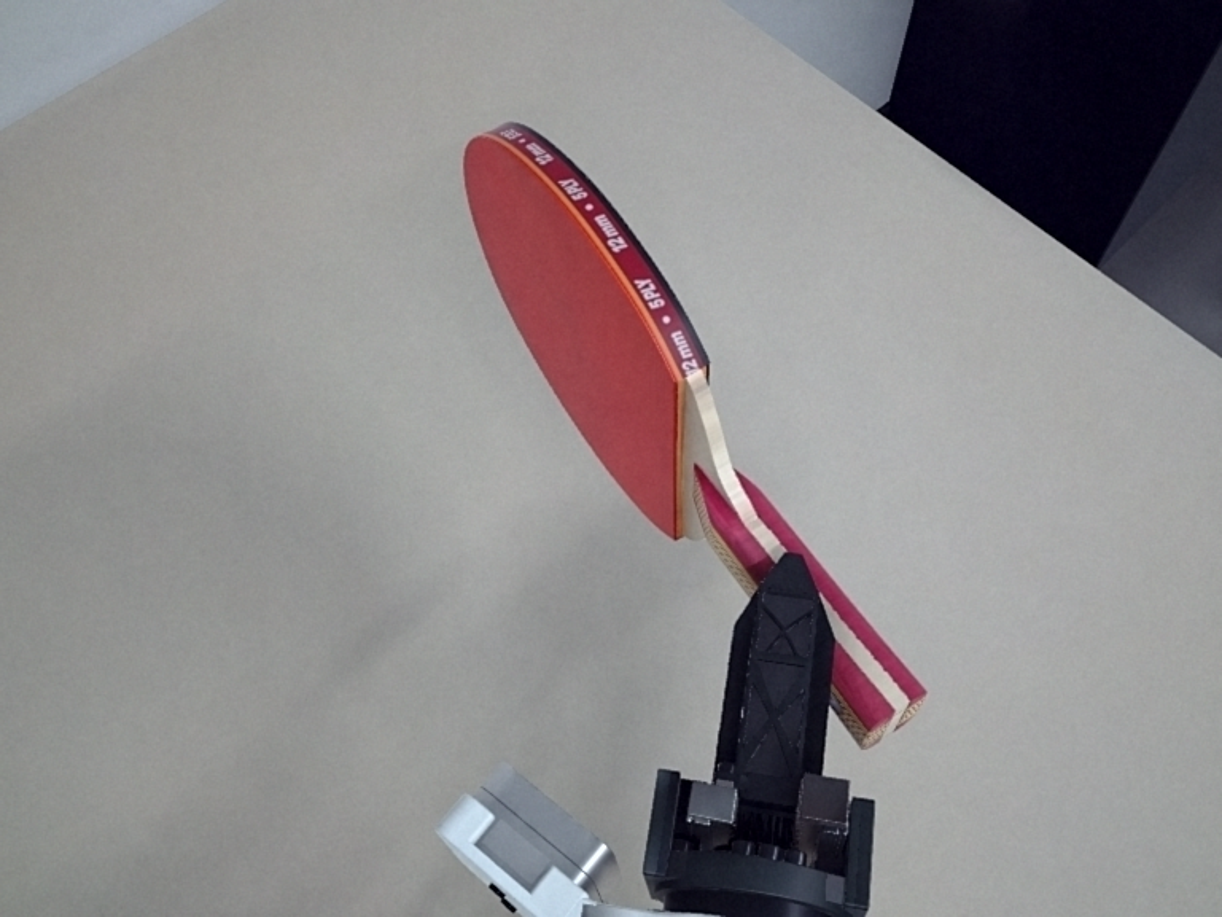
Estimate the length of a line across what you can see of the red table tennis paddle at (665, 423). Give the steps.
Real span ≈ 23.5 cm
Endpoints: (482, 133), (870, 748)
Apparent span = √((870 − 482)² + (748 − 133)²) = 727 px
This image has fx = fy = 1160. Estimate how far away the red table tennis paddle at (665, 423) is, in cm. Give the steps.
Depth = focal length × real span ÷ apparent span = 1160 × 23.5 ÷ 727 = 37.5 cm
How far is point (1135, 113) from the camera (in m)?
1.360
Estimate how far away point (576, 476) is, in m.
0.595
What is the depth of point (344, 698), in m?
0.544
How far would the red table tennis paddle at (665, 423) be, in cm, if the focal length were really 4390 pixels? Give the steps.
Depth = focal length × real span ÷ apparent span = 4390 × 23.5 ÷ 727 = 141.9 cm
